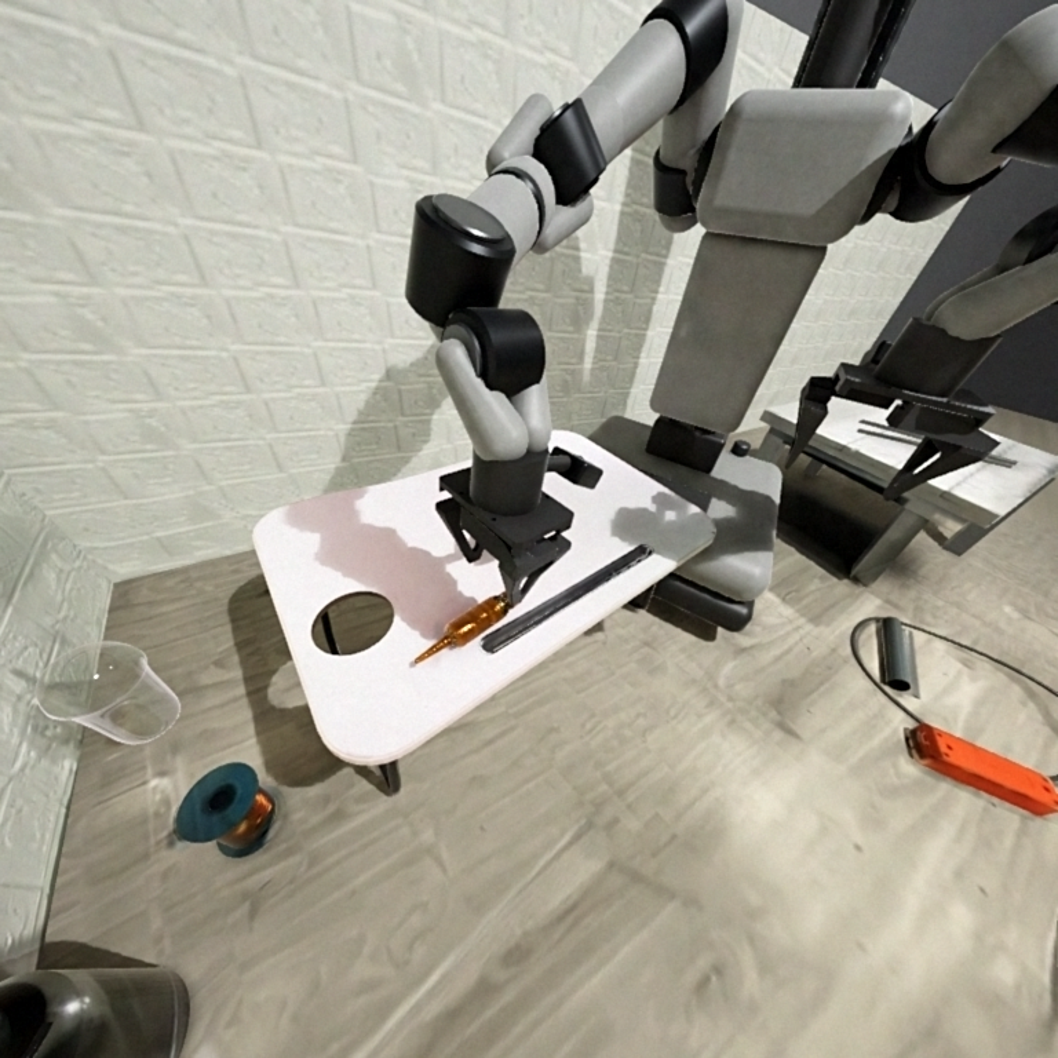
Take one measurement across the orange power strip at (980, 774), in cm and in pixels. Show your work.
Actual span: about 6.6 cm
Opposite edges: (975, 788), (991, 752)
Span in pixels = sqrt((991 - 975)^2 + (788 - 752)^2) = 39 px
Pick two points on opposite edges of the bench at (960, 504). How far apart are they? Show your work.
Actual span: about 52.5 cm
Opposite edges: (850, 577), (1044, 451)
Span in pixels = sqrt((1044 - 850)^2 + (577 - 451)^2) = 231 px
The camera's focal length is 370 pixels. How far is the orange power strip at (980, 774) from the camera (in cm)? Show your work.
Depth = focal length * actual span / span in pixels = 370 * 6.6 / 39 = 62.6 cm
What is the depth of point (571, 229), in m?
0.409
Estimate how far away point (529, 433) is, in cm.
25.5
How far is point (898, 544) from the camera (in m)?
0.812
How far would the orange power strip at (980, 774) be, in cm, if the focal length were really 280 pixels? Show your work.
Depth = focal length * actual span / span in pixels = 280 * 6.6 / 39 = 47.4 cm
